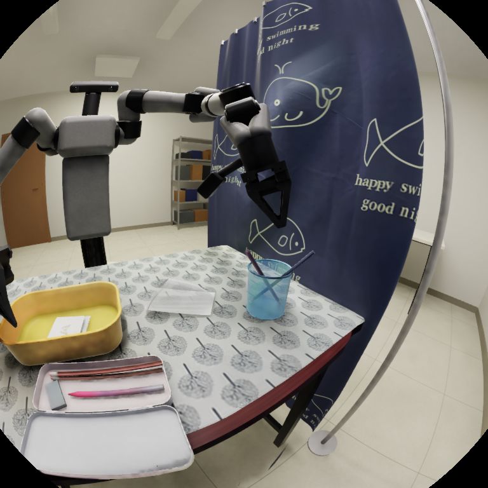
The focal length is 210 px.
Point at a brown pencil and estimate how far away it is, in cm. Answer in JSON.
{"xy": [116, 375], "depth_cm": 21.8}
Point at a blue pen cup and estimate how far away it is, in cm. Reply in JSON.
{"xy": [262, 293], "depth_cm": 38.2}
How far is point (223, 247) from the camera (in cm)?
81.0
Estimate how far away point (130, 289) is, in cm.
45.9
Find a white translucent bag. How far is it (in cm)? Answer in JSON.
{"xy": [159, 300], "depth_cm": 36.3}
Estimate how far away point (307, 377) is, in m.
0.262
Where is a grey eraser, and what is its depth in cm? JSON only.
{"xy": [54, 386], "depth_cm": 15.9}
